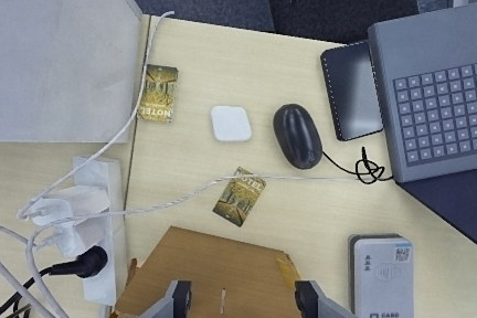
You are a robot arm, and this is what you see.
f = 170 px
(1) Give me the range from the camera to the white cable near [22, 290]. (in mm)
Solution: 142 mm.
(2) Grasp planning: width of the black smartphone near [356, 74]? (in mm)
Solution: 73 mm.
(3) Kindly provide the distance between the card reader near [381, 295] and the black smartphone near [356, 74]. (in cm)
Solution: 33 cm.
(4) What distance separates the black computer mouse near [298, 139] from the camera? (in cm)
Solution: 23 cm.
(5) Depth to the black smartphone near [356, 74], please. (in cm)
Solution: 25 cm.
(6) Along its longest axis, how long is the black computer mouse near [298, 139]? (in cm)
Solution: 10 cm.
